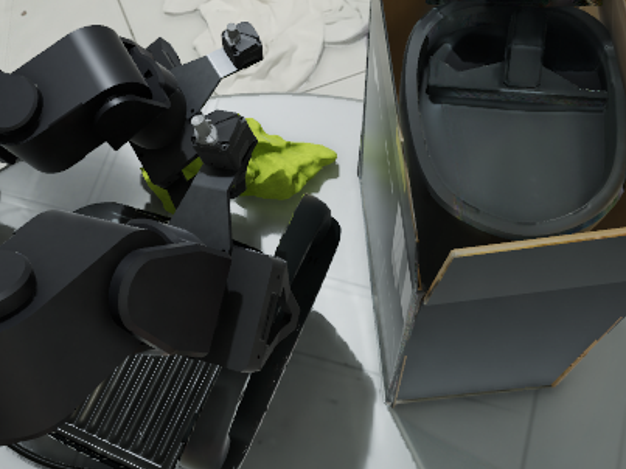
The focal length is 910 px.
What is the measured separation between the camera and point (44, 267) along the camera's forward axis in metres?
0.40

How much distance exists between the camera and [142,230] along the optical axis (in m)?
0.42

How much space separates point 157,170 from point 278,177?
0.14 metres

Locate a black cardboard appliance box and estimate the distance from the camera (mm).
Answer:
(556, 300), 570 mm

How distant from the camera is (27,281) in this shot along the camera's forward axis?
1.237 feet

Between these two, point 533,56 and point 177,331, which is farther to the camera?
point 533,56

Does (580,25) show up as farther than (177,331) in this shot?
Yes

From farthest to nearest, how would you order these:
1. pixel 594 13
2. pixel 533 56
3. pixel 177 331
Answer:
pixel 594 13 > pixel 533 56 > pixel 177 331

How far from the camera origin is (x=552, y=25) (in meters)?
0.61

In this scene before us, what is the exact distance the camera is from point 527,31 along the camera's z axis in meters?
0.59

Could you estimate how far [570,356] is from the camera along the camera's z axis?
0.71m

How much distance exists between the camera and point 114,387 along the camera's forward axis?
75.4 cm

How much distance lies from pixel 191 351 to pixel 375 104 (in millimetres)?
290

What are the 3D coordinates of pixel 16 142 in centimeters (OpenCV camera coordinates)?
(-20.9, -6.5, 63.8)

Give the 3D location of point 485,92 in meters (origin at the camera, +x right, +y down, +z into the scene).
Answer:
(0.109, -0.090, 0.583)

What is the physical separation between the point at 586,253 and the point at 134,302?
0.24m

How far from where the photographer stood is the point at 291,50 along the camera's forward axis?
1.75m

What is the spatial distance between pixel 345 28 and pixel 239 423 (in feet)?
4.30
